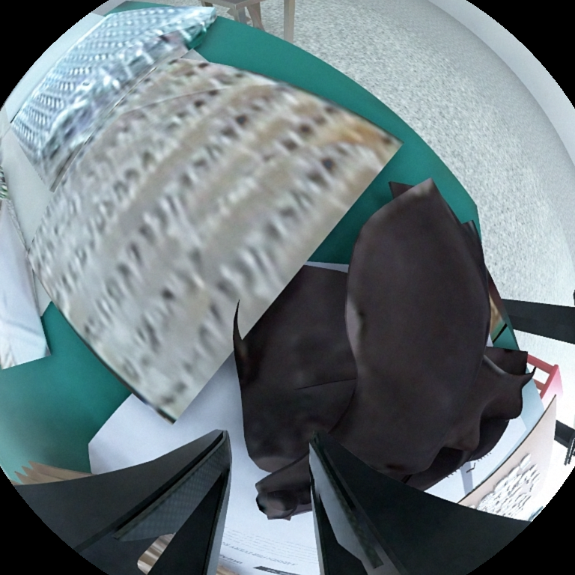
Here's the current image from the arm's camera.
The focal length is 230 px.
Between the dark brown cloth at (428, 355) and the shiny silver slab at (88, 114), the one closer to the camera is the dark brown cloth.
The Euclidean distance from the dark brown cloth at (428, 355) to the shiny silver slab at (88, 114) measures 9.7 inches.
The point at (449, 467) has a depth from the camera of 3.9 inches.
